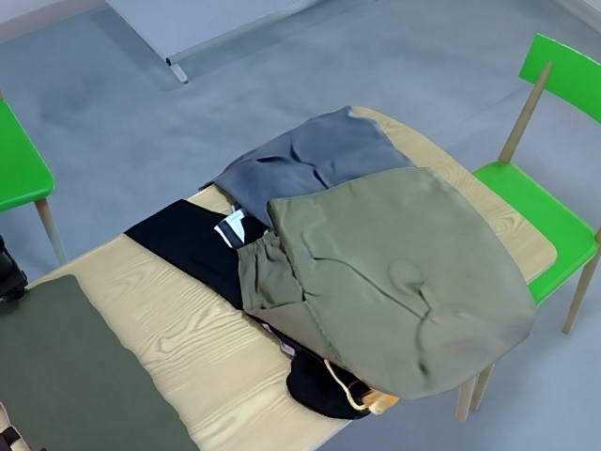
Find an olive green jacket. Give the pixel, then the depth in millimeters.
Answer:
[310, 294], 1724 millimeters

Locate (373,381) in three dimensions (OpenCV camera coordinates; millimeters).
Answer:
(128, 273, 1651)

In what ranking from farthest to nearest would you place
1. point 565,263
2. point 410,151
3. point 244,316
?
point 565,263
point 410,151
point 244,316

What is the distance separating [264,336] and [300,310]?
10.7 cm

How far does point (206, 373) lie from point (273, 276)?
0.227 m

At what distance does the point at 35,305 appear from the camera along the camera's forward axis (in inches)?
69.44

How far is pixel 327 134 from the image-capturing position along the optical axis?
207.3 cm

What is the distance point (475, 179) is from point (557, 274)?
1.288 ft

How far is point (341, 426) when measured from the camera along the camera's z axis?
1676 mm

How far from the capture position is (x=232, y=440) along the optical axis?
5.377ft

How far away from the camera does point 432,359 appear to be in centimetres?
166.7

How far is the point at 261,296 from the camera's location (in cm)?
179.5

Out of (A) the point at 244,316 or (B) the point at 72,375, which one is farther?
(A) the point at 244,316

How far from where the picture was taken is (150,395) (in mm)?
1666

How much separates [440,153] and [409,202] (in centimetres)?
29.1

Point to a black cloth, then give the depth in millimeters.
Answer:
[216, 260], 1869 millimeters

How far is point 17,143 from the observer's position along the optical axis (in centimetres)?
242.1

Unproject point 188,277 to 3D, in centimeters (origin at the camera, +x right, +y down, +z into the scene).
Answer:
(-22.1, 10.3, 184.8)

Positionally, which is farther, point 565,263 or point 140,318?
point 565,263
